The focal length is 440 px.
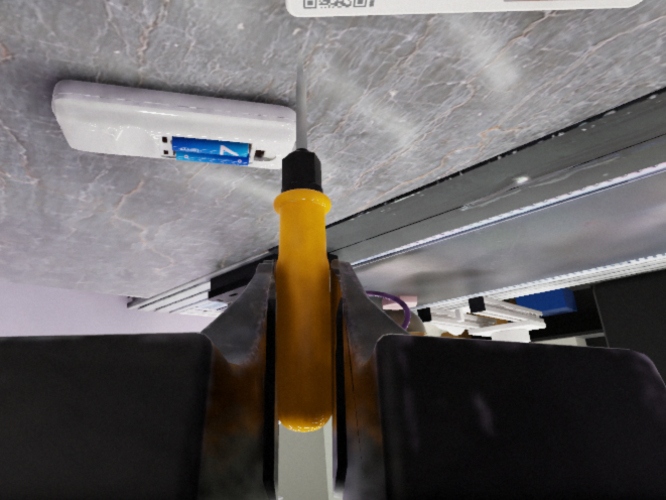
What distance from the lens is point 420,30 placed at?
21.9 centimetres

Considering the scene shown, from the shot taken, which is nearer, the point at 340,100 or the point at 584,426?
the point at 584,426

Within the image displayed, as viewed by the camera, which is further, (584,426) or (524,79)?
(524,79)

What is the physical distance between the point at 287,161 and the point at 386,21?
109 mm

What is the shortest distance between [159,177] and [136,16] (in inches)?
5.90

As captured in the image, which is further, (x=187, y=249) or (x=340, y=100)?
(x=187, y=249)

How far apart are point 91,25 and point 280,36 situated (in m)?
0.09

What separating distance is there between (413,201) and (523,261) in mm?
305

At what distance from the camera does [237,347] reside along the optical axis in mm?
72

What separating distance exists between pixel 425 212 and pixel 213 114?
0.25m

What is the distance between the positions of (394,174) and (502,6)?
18.0 cm

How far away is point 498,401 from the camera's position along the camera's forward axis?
3.1 centimetres

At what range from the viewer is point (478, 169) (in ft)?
1.18

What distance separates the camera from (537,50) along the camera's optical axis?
0.24 m

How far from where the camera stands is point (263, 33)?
0.693ft

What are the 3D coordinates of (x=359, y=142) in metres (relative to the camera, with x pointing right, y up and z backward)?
(0.018, 0.075, -0.309)

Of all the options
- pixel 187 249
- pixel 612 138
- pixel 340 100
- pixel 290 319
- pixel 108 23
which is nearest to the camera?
pixel 290 319

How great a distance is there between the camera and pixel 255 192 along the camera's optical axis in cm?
36.6

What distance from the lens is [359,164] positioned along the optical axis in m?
0.34

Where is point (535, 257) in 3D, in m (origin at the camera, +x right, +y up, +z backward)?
(0.281, -0.011, -0.616)

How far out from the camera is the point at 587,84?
0.27 m

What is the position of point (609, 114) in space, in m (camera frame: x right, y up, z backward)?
(0.185, 0.091, -0.301)

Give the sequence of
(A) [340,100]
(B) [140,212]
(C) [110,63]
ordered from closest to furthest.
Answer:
(C) [110,63] < (A) [340,100] < (B) [140,212]
